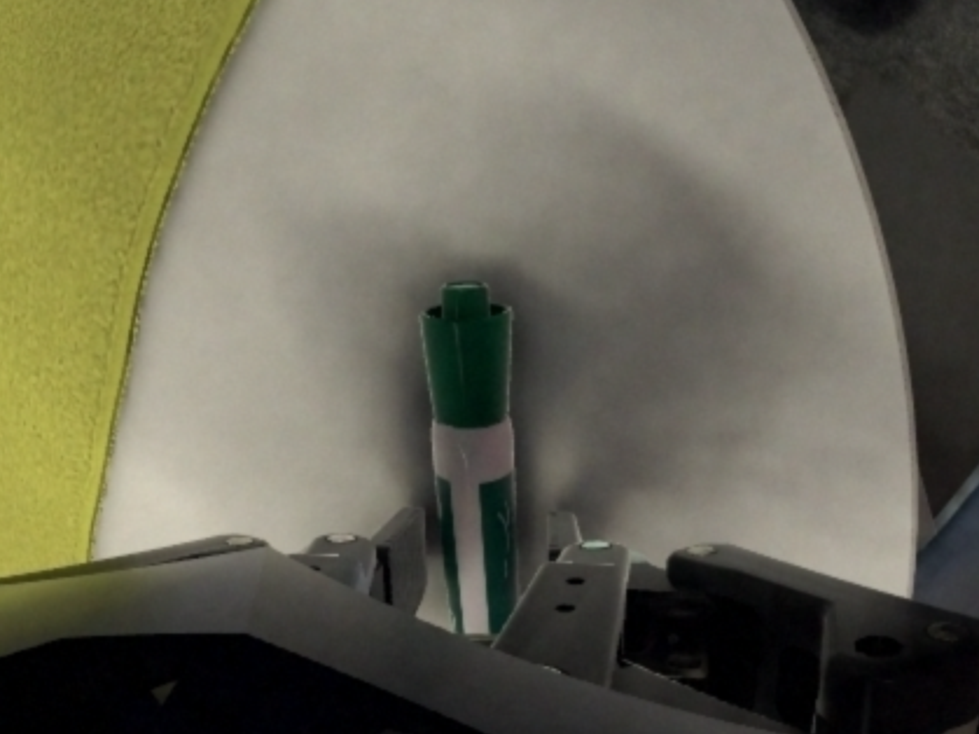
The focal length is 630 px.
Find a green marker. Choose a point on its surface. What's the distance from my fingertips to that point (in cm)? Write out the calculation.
Where the fingertips would meet: pixel (487, 549), depth ≈ 14.7 cm
Green marker: pixel (482, 552), depth ≈ 13.2 cm
Forward = object depth − fingertip depth = 13.2 − 14.7 = -1.5 cm
Right of the fingertips ≈ 0.0 cm
Down from the fingertips ≈ -0.5 cm
Straight-line distance = √(forward² + right² + down²) = √((-1.5)² + 0.0² + (-0.5)²) = 1.6 cm
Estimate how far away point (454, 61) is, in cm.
12.6
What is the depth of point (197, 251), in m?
0.14
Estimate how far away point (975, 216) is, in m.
0.83
